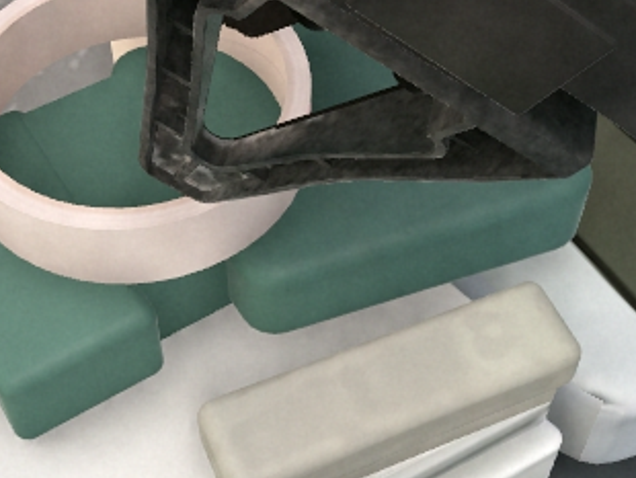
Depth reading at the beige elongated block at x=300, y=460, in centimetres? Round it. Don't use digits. Twenty-five centimetres.
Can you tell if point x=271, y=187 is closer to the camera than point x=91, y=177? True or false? True.
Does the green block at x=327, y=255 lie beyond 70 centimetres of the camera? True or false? False.
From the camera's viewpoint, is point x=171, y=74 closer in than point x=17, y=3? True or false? True.
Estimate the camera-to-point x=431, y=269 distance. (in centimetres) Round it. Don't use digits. Thirty centimetres.
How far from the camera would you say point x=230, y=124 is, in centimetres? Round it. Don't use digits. Thirty-one centimetres.
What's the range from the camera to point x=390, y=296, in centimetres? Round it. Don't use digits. Thirty centimetres.
